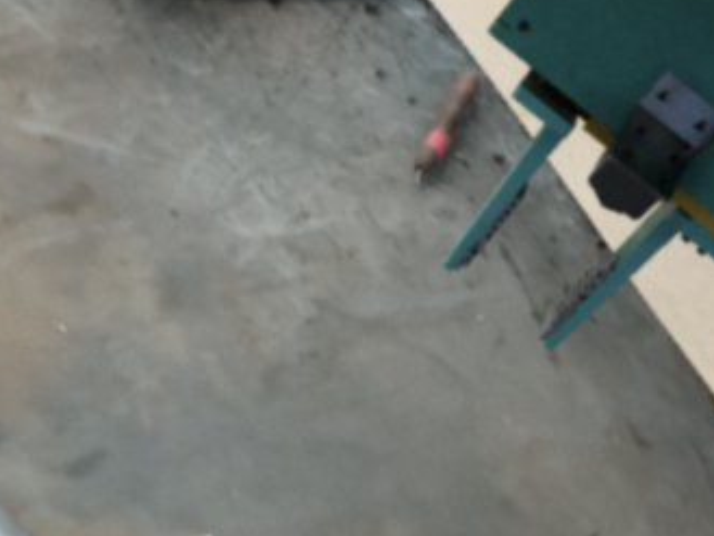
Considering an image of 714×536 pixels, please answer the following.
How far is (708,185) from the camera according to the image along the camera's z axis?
0.377 metres

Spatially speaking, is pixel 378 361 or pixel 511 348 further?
pixel 511 348

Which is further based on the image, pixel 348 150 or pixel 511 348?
pixel 348 150

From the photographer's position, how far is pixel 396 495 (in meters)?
0.592

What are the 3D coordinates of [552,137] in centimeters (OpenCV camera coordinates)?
(7.7, -5.1, 39.6)

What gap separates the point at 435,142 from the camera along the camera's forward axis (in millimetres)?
762

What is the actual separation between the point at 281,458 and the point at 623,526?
0.231 meters

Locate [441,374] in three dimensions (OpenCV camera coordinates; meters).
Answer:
(0.055, 0.069, 0.657)

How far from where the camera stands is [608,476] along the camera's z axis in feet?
2.175

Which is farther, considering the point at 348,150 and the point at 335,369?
the point at 348,150

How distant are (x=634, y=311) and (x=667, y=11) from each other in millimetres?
444

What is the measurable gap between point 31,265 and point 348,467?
0.704 ft

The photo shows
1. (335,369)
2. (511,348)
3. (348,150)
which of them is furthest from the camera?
(348,150)

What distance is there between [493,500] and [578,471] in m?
0.072

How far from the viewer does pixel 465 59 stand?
34.33 inches

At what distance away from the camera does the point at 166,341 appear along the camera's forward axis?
58.9 cm

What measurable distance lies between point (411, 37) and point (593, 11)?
0.506 m

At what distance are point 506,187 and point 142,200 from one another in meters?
0.304

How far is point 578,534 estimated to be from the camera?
62.6 cm

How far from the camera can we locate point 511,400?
668mm

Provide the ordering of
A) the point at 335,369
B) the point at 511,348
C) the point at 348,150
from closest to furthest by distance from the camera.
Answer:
the point at 335,369
the point at 511,348
the point at 348,150

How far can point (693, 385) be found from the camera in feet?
2.467

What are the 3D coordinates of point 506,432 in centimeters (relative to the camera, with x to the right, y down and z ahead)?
(9.7, 10.6, 65.1)
